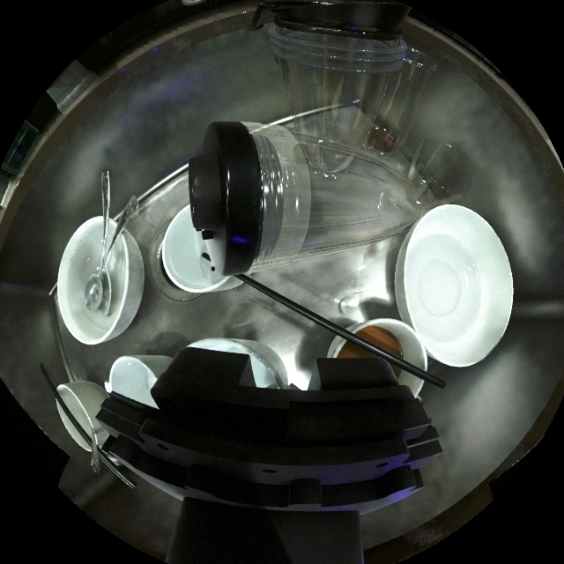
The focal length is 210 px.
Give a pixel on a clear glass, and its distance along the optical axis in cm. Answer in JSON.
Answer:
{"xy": [432, 181], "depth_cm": 15.1}

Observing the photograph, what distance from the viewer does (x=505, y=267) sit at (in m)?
0.14

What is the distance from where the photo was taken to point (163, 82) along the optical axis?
4.73 inches

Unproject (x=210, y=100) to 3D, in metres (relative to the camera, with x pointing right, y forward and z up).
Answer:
(-0.086, 0.173, 0.216)

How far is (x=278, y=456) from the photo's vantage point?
2.5cm

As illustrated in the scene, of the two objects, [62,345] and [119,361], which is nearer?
[119,361]

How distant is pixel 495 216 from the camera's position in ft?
0.48

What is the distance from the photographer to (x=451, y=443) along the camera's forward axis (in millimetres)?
89

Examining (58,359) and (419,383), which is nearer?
(419,383)

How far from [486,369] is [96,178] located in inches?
19.89

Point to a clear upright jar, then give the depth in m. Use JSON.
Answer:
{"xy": [330, 76], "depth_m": 0.089}

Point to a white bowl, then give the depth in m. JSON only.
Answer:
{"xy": [457, 247], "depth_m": 0.190}

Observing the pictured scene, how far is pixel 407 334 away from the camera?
0.15 metres

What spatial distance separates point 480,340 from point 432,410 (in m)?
0.10

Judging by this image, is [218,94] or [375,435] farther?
[218,94]

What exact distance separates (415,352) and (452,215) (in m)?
0.15

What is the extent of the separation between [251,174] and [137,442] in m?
0.10

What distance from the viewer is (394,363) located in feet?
0.45

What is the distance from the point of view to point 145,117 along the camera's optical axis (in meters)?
0.15

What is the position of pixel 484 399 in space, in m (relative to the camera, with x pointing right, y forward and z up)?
(0.178, 0.100, -0.103)
